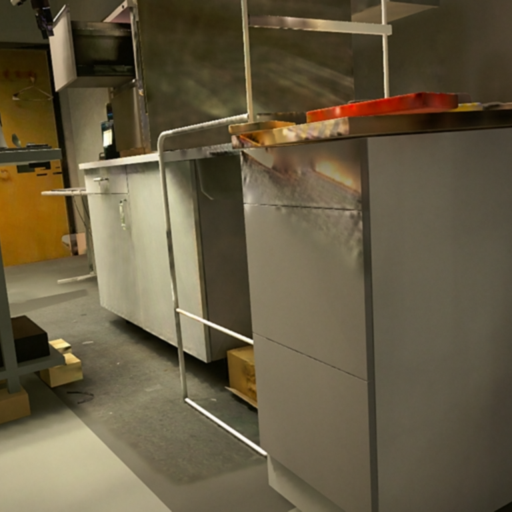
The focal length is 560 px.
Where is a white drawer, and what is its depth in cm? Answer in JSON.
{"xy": [112, 180], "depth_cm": 262.5}
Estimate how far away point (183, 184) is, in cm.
200.8
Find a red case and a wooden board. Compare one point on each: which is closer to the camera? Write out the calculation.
Red case: at (391, 106), depth: about 93.3 cm
Wooden board: at (233, 127), depth: about 118.2 cm
Compare the depths: 93.3 < 118.2
Closer: red case
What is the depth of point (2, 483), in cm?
156.2
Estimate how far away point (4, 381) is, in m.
2.341
